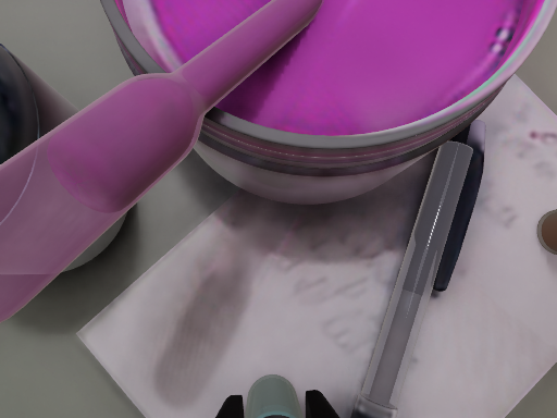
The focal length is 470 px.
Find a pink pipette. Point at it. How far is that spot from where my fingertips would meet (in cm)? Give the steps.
Where the fingertips would meet: pixel (274, 414), depth ≈ 10.4 cm
Pink pipette: pixel (40, 205), depth ≈ 5.2 cm
Ahead = object depth − fingertip depth = 5.2 − 10.4 = -5.2 cm
Right of the fingertips ≈ -2.5 cm
Down from the fingertips ≈ -4.5 cm
Distance = √(ahead² + right² + down²) = √((-5.2)² + (-2.5)² + (-4.5)²) = 7.3 cm
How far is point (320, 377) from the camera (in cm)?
14.1
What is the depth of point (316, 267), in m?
0.145
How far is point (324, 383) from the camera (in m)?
0.140
